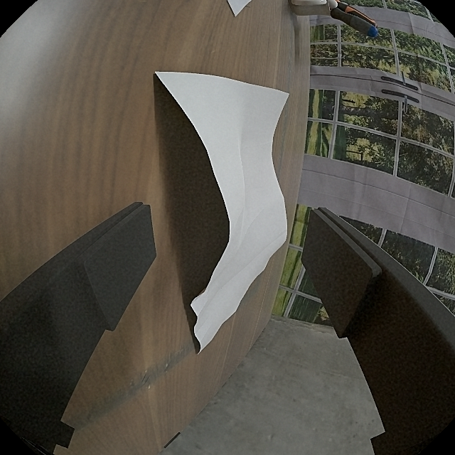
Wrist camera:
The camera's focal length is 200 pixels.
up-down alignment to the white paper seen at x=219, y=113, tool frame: up: 2 inches
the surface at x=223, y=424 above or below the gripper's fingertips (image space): below
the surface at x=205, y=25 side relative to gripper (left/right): left
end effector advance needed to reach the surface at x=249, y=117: 5 inches
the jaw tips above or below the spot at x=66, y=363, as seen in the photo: above
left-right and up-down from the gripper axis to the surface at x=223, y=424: left: 0 inches and down: 15 inches
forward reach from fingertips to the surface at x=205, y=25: 3 inches
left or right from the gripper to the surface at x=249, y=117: right
